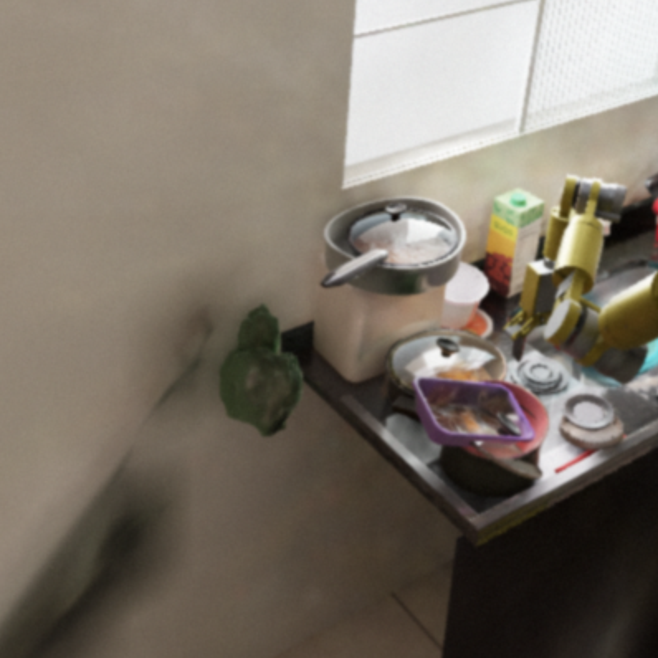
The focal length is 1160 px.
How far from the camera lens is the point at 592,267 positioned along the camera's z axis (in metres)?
1.820

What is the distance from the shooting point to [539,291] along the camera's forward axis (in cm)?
204.9

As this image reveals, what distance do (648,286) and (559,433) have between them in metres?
0.552

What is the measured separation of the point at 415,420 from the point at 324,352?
0.236 metres

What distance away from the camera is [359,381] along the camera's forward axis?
213.7 centimetres

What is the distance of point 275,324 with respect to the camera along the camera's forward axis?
2.071 metres

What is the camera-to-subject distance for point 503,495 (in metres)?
1.916

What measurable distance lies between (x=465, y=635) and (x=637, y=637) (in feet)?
1.905

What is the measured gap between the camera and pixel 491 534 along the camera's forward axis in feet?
6.126

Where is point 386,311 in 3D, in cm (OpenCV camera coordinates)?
(10.3, -3.2, 207.2)

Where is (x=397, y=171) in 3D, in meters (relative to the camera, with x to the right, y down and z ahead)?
(0.129, -0.295, 2.149)

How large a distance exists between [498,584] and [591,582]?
0.964 ft

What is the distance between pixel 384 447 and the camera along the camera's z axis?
199.9 cm

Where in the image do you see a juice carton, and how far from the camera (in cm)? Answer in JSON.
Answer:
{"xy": [503, 250], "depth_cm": 233.7}

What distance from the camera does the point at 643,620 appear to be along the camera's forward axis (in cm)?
241.5
